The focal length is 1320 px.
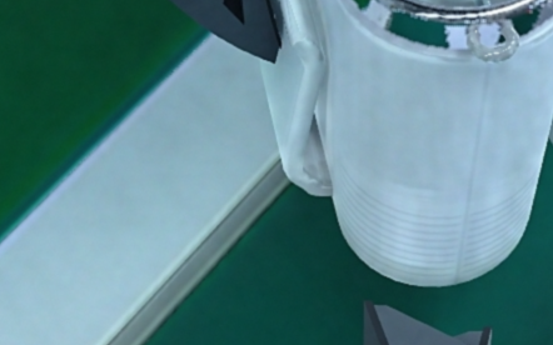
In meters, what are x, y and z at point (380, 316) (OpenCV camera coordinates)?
(0.008, 0.011, 0.103)

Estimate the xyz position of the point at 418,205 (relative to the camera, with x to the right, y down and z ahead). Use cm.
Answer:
(2.4, 0.6, 22.4)

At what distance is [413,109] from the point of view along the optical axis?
202mm

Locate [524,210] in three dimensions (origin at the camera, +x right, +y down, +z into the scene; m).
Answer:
(0.045, 0.007, 0.240)

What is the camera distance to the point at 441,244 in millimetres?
234

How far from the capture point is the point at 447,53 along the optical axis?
0.622ft

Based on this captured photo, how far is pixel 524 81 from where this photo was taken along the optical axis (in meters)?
0.198

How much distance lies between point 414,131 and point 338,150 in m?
0.028

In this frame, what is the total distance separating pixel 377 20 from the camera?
19.1cm

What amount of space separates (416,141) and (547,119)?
0.024 m

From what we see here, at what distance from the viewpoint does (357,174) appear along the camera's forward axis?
22.8cm

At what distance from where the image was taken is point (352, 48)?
201mm

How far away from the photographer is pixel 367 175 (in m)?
0.225

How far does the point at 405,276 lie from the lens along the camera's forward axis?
9.70 inches
